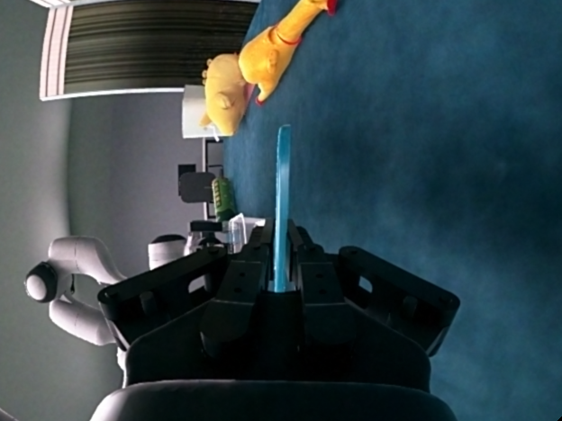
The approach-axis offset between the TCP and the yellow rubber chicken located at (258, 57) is 0.208 meters.
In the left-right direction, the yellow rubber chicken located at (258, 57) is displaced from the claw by 0.030 meters left.
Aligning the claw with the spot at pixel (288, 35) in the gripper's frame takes 0.009 meters right and 0.177 meters up.
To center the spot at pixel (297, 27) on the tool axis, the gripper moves 0.019 meters right and 0.182 meters up.
